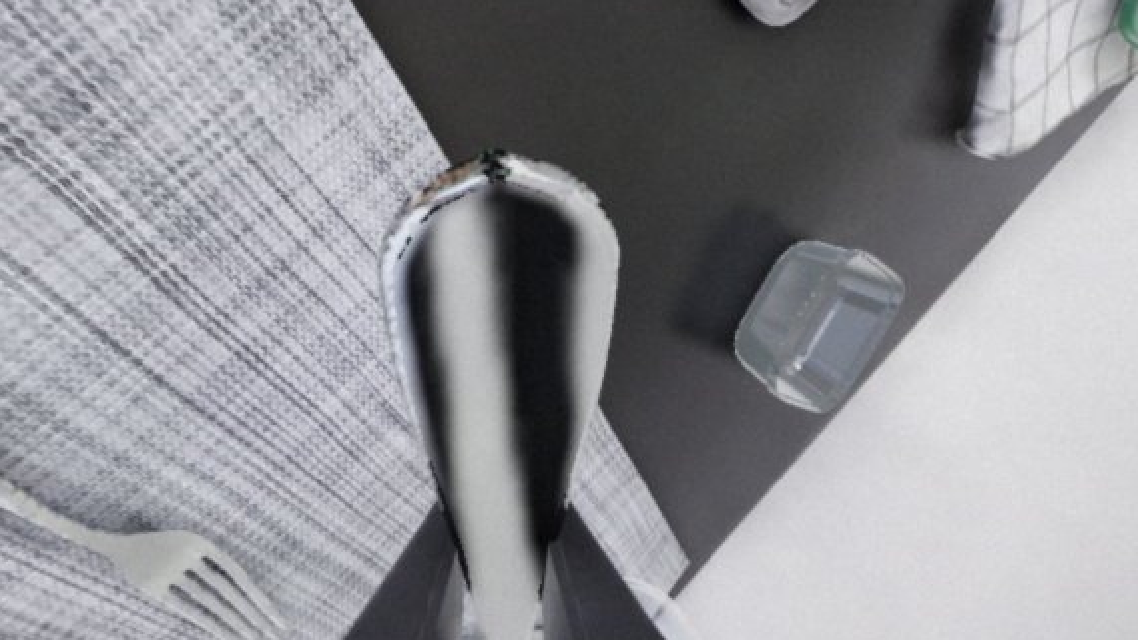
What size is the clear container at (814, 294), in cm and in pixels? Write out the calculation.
Real size ≈ 7.4 cm
Opposite edges: (773, 392), (858, 251)
Size in the image = √((858 - 773)² + (392 - 251)²) = 165 px
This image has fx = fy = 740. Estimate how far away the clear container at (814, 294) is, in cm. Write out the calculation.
Distance = focal length · real size / size in the image = 740 · 7.4 / 165 = 33.2 cm
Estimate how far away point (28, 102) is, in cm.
15.9
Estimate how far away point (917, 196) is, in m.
0.42
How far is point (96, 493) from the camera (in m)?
0.21
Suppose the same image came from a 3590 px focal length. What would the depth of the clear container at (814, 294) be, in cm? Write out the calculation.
Distance = focal length · real size / size in the image = 3590 · 7.4 / 165 = 161.0 cm
